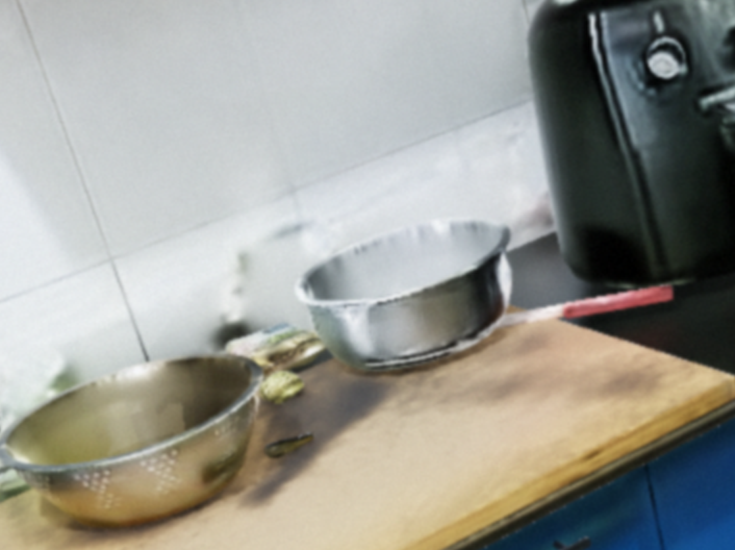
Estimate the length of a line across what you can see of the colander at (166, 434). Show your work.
Actual span: about 19.8 cm
Opposite edges: (25, 482), (257, 404)
Span in pixels = sqrt((257 - 25)^2 + (482 - 404)^2) = 245 px
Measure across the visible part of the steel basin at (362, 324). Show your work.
Actual span: about 19.7 cm
Opposite edges: (313, 328), (511, 262)
Span in pixels = sqrt((511 - 313)^2 + (328 - 262)^2) = 209 px
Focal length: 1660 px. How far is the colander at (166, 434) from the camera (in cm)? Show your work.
Depth = focal length * actual span / span in pixels = 1660 * 19.8 / 245 = 134.2 cm
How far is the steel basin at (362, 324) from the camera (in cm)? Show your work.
Depth = focal length * actual span / span in pixels = 1660 * 19.7 / 209 = 156.5 cm
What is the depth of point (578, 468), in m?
1.34
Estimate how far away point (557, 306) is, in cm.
164.4
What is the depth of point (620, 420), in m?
1.38
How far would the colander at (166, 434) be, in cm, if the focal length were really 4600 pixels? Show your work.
Depth = focal length * actual span / span in pixels = 4600 * 19.8 / 245 = 371.8 cm
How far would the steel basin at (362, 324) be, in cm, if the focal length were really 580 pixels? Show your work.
Depth = focal length * actual span / span in pixels = 580 * 19.7 / 209 = 54.7 cm
